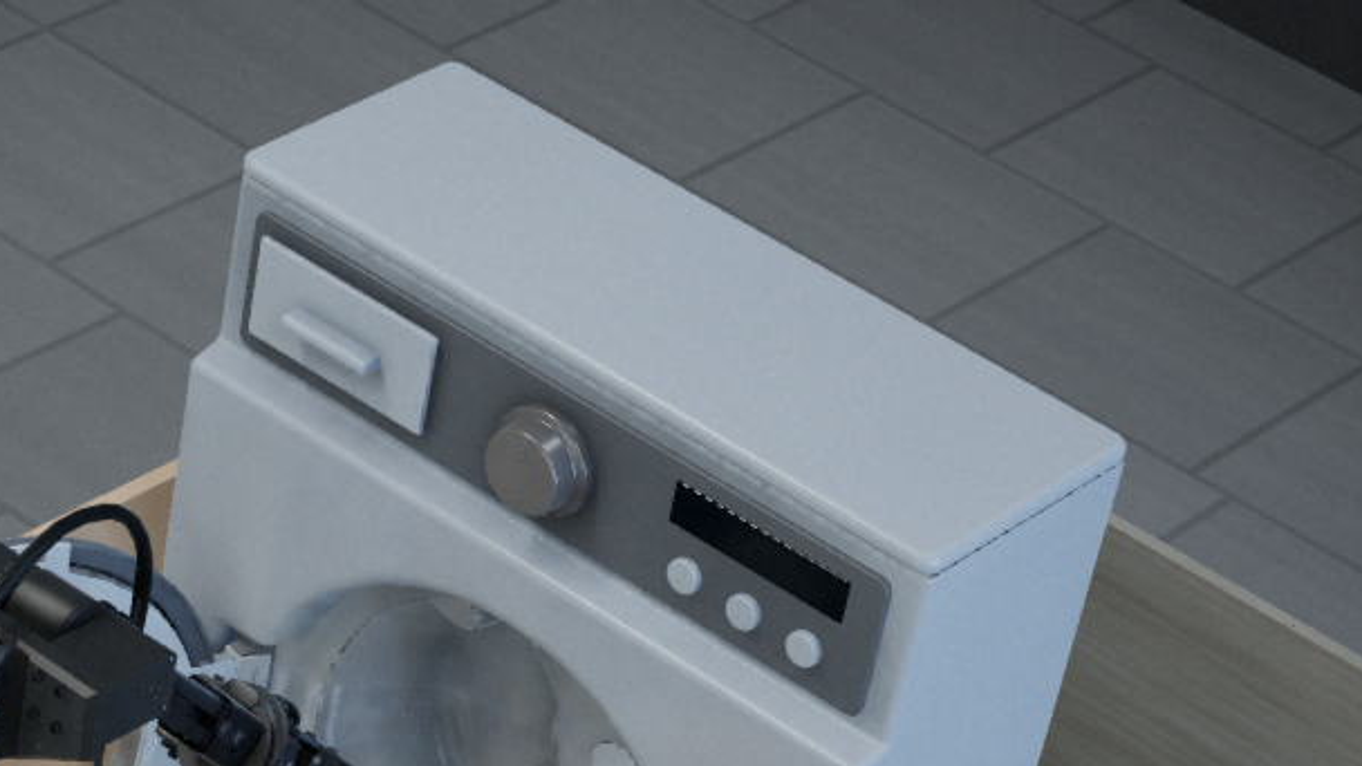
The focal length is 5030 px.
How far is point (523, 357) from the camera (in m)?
2.10
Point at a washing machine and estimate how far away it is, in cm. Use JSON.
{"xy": [854, 587], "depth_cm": 202.0}
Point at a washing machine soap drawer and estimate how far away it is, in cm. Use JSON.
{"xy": [370, 366], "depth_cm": 214.2}
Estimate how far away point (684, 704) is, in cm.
209.1
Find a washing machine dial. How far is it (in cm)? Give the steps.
Location: (534, 446)
Endpoints: (538, 403), (538, 514)
Span in pixels = 514 − 403 = 111 px
Real span ≈ 4.6 cm
Distance from the camera = focal length × real span ÷ span in pixels = 5030 × 4.6 ÷ 111 = 208.5 cm
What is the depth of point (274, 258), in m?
2.17
